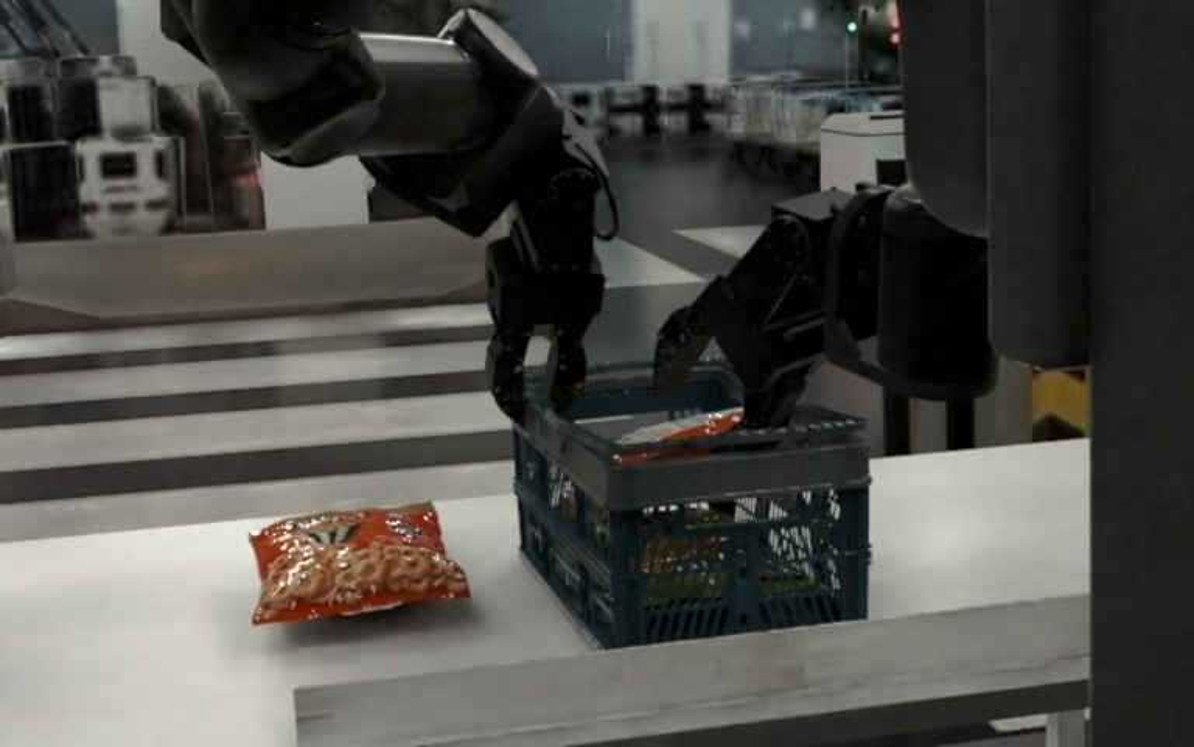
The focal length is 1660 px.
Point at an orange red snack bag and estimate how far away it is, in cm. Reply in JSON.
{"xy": [359, 579], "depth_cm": 127.6}
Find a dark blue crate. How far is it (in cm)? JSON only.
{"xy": [826, 462], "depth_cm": 117.9}
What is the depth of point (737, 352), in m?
1.148
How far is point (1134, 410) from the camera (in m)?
0.600
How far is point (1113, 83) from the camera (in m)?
0.594
